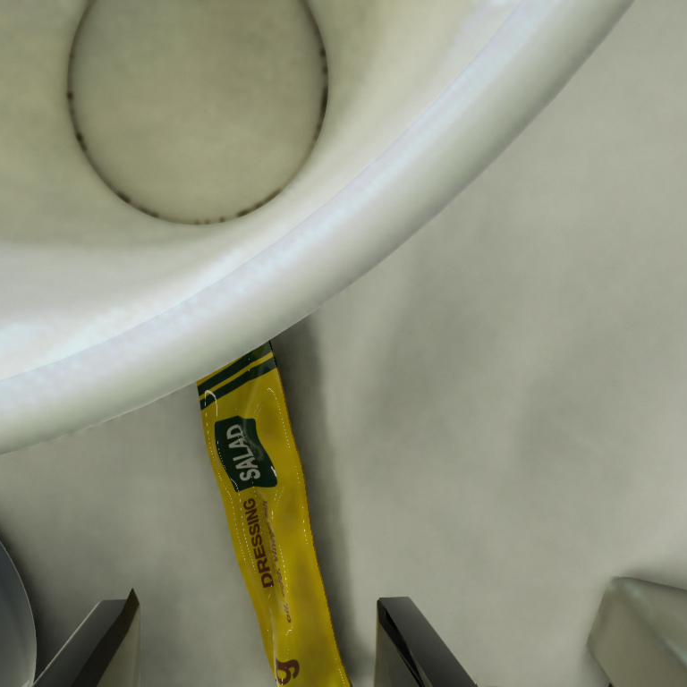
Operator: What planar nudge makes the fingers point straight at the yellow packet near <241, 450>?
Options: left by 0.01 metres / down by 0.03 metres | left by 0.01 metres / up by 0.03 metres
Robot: left by 0.01 metres / up by 0.03 metres
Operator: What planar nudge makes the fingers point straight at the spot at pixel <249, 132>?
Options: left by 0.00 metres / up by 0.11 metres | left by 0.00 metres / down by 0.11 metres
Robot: left by 0.00 metres / up by 0.11 metres
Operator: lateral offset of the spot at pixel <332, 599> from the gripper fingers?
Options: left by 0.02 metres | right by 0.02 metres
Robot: right by 0.02 metres
